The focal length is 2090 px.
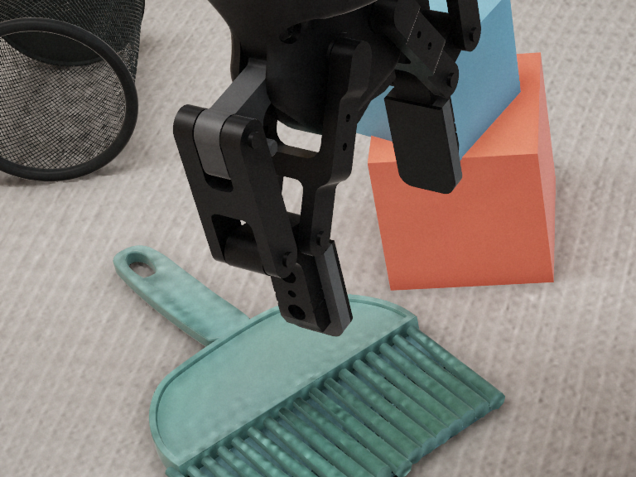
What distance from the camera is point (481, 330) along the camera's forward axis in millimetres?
860

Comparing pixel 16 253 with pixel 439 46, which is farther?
pixel 16 253

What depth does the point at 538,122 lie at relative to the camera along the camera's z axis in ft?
2.779

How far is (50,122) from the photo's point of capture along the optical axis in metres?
1.018

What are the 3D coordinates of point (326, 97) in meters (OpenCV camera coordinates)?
(0.003, -0.043, 0.633)

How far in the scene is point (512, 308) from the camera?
34.14 inches

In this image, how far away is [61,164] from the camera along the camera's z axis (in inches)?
39.22

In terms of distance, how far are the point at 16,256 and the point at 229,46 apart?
0.172 metres

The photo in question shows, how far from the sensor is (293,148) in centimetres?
65.3

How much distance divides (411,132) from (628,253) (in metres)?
0.199

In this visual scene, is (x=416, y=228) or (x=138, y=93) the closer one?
(x=416, y=228)

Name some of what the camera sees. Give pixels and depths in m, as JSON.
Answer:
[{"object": "orange cube", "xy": [459, 224], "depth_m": 0.860}, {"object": "black mesh pen holder", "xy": [39, 26], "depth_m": 0.932}]

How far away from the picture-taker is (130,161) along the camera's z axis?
3.244 feet

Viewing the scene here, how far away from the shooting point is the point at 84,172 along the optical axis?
98.1cm

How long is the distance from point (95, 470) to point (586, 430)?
0.196 m

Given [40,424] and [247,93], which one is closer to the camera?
[247,93]

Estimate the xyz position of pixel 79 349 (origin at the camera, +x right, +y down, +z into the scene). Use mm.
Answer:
(-102, 48, 892)

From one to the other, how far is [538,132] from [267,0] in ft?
0.870
